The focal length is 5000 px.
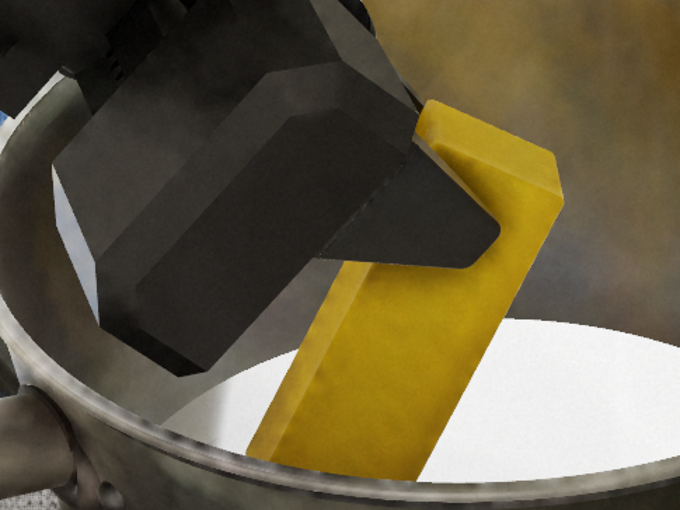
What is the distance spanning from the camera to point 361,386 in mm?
943

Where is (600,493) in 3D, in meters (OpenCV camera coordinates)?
(0.046, 0.042, 0.874)

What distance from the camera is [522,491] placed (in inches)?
34.16

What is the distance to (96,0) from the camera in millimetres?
872

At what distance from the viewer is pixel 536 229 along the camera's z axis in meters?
0.933

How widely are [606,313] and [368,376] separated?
4.70 inches

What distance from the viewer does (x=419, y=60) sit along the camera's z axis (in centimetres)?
103.4

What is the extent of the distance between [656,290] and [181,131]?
0.770ft

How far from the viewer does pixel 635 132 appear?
1.032 metres

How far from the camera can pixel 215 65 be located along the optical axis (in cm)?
83.2

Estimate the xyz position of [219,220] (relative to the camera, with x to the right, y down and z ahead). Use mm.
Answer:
(-20, -6, 824)

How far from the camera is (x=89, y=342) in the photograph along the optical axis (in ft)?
3.289

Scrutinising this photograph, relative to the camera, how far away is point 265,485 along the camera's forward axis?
88.0cm

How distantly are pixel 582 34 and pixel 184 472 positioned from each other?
0.589 feet

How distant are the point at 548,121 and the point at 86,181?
21.2cm

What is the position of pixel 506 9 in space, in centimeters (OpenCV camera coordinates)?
(3.4, -5.1, 102.9)
